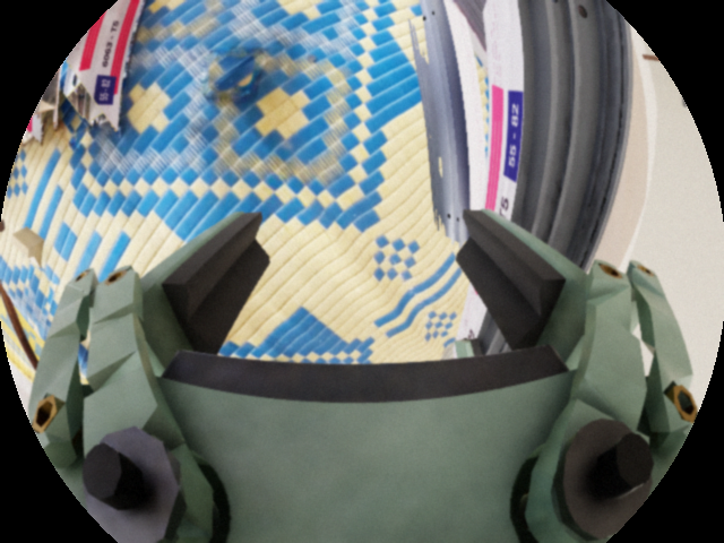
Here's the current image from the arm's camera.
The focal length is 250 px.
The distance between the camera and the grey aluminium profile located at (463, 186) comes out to 0.30 metres.
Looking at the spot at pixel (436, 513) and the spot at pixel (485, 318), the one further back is the spot at pixel (485, 318).
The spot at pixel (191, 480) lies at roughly 0.01 metres from the camera.
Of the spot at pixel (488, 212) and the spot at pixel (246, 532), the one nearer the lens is the spot at pixel (246, 532).
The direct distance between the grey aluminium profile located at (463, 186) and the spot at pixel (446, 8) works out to 0.25 metres.
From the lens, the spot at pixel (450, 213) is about 0.35 metres away.
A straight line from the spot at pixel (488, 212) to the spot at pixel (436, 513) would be 0.09 metres long.
